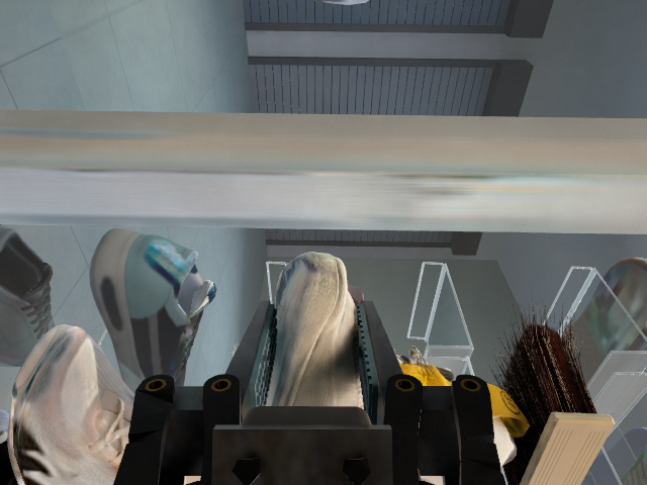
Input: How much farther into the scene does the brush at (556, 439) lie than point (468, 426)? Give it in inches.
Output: 4.8 inches
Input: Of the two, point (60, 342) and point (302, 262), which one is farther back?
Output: point (60, 342)
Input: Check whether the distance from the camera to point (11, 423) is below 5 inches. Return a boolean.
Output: false
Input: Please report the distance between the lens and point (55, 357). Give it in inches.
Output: 10.4 inches
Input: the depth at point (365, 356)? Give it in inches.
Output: 6.2 inches
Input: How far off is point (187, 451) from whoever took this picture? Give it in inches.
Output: 5.1 inches
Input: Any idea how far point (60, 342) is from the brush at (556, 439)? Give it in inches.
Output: 12.0 inches
